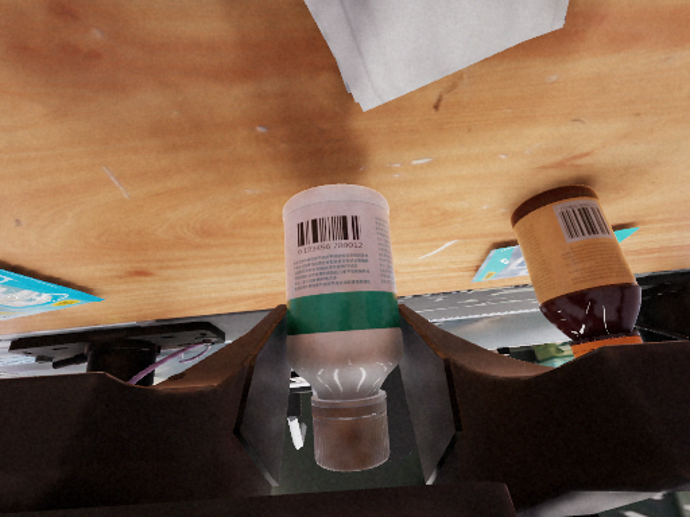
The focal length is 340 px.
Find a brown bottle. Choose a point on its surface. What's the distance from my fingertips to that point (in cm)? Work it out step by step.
Where the fingertips would meet: at (342, 301), depth ~ 14.4 cm
Brown bottle: at (555, 251), depth ~ 17.4 cm
Forward = object depth - fingertip depth = 17.4 - 14.4 = 3.0 cm
Right of the fingertips ~ 10.9 cm
Down from the fingertips ~ -2.2 cm
Total distance = sqrt(forward**2 + right**2 + down**2) = sqrt(3.0**2 + 10.9**2 + (-2.2)**2) = 11.5 cm
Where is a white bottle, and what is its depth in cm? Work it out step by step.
Position in the image: (333, 349)
Opposite edges: (340, 184), (346, 406)
Size in pixels = sqrt((346 - 340)**2 + (406 - 184)**2) = 222 px
Actual size ~ 7.9 cm
Depth = focal length * actual size / size in pixels = 340 * 7.9 / 222 = 12.1 cm
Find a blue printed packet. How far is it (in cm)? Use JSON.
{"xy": [22, 296], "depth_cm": 22.1}
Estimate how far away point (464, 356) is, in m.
0.085
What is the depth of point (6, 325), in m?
0.304
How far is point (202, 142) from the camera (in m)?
0.129
